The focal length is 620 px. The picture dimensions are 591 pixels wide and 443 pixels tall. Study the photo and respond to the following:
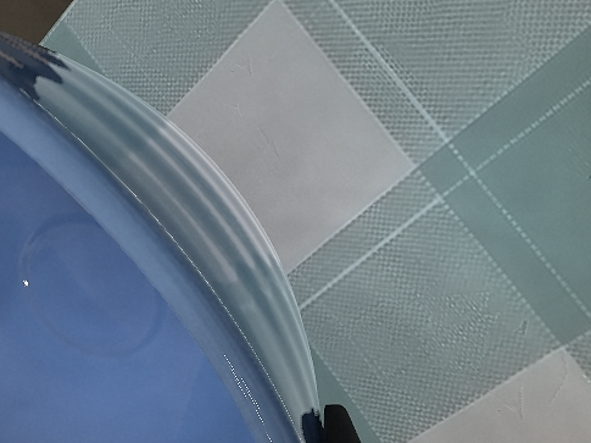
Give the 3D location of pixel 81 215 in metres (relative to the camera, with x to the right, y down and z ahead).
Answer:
(-0.055, -0.002, 0.161)

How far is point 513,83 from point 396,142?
4.1cm

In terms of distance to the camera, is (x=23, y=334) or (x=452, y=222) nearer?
(x=23, y=334)

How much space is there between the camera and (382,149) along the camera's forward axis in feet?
0.70

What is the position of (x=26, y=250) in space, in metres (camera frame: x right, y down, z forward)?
(-0.073, 0.008, 0.170)

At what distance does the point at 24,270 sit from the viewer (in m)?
0.17

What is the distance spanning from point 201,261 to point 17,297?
126 millimetres

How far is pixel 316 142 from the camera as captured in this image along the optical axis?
0.22 meters

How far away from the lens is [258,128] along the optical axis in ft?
0.75

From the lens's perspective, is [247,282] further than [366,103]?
No

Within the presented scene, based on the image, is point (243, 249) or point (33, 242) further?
point (33, 242)

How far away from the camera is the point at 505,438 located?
214mm

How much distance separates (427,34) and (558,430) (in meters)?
0.14

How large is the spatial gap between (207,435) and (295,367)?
0.09 metres

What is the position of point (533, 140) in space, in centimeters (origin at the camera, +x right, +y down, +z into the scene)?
(7.5, -2.5, 19.5)

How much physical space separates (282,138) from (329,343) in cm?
7.8

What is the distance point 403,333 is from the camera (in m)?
0.22

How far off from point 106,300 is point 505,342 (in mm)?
129

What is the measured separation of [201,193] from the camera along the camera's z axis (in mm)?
89

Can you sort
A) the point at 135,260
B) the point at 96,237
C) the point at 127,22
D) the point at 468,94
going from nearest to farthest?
1. the point at 135,260
2. the point at 96,237
3. the point at 468,94
4. the point at 127,22

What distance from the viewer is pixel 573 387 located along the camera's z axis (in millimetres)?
202

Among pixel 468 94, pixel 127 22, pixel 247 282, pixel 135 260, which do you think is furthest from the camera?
pixel 127 22

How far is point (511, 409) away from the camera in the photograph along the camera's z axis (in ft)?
0.69
